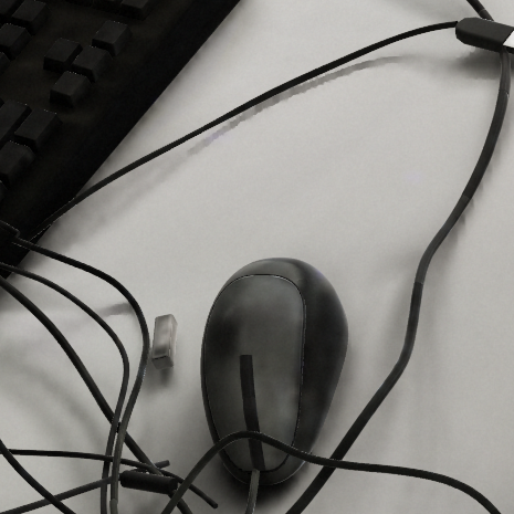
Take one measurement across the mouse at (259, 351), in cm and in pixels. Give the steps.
Physical span ≈ 6.3 cm
Endpoints: (201, 345), (344, 360)
Span in pixels = sqrt((344 - 201)^2 + (360 - 345)^2) = 144 px
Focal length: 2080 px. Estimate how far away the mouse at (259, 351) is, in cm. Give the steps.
Depth = focal length * physical span / span in pixels = 2080 * 6.3 / 144 = 91.0 cm
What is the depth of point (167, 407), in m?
0.928
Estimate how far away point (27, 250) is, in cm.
101.6
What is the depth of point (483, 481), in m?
0.853
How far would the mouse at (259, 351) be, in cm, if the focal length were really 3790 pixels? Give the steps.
Depth = focal length * physical span / span in pixels = 3790 * 6.3 / 144 = 165.8 cm
